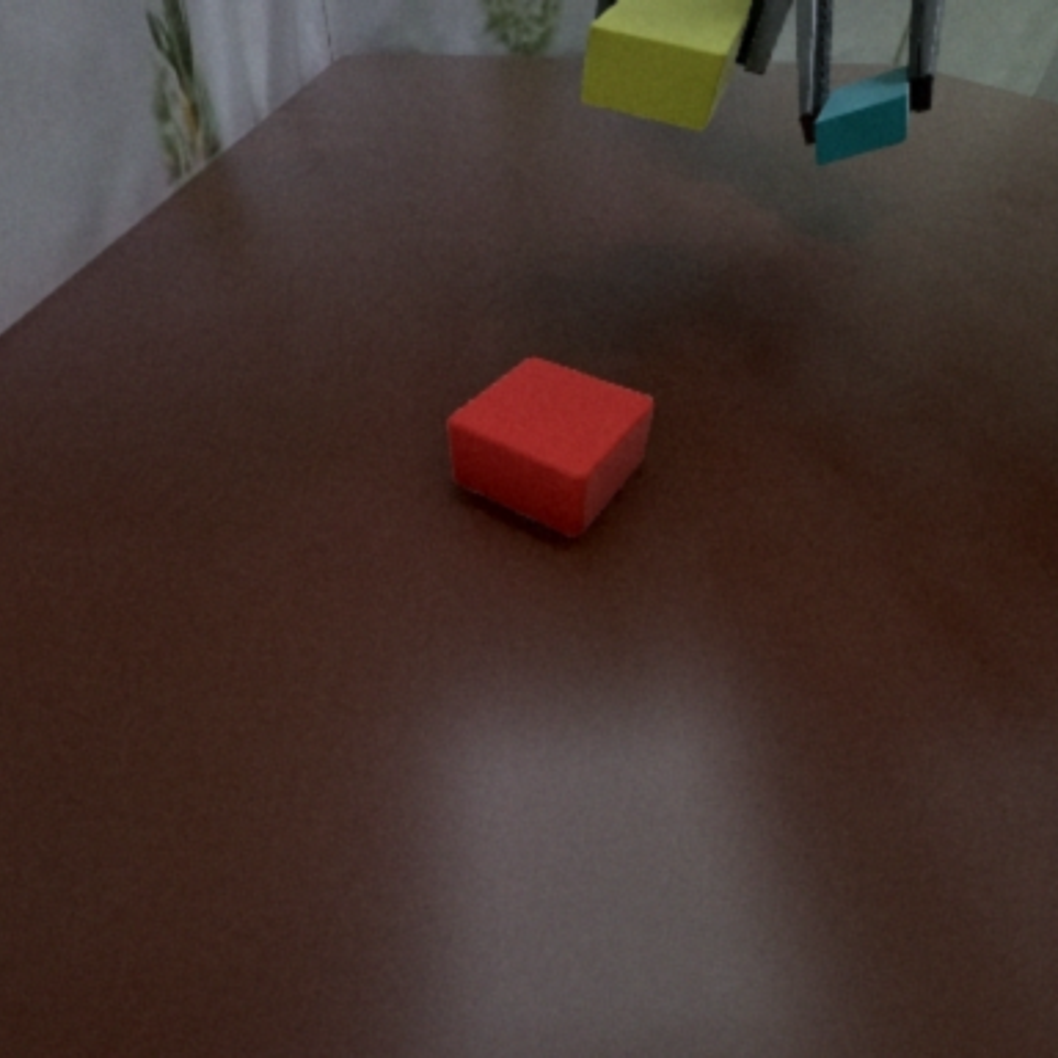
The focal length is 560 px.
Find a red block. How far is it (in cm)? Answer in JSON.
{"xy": [546, 464], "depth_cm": 9.5}
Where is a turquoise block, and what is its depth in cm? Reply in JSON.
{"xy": [885, 97], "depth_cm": 19.5}
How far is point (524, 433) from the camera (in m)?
0.10
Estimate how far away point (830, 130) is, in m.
0.20
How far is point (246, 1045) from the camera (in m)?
0.06
